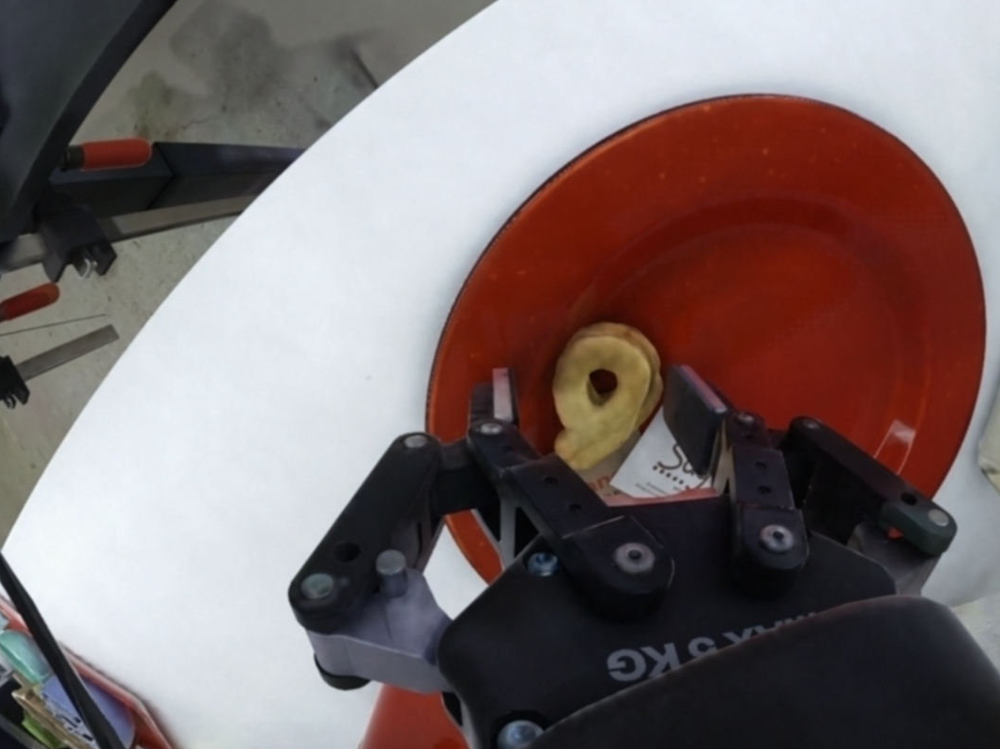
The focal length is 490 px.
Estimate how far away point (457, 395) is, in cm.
17.2
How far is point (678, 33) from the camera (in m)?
0.144
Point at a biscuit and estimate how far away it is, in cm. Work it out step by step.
Location: (604, 420)
Edges: (564, 425), (646, 338)
Size in pixels = √((646 − 564)² + (425 − 338)²) = 120 px
Physical size ≈ 4.3 cm
Distance from the camera = focal length × physical size ÷ size in pixels = 490 × 4.3 ÷ 120 = 17.6 cm
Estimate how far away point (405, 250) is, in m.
0.179
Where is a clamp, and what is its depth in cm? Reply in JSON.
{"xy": [65, 221], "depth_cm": 21.5}
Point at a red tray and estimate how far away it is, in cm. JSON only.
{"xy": [148, 743], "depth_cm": 44.8}
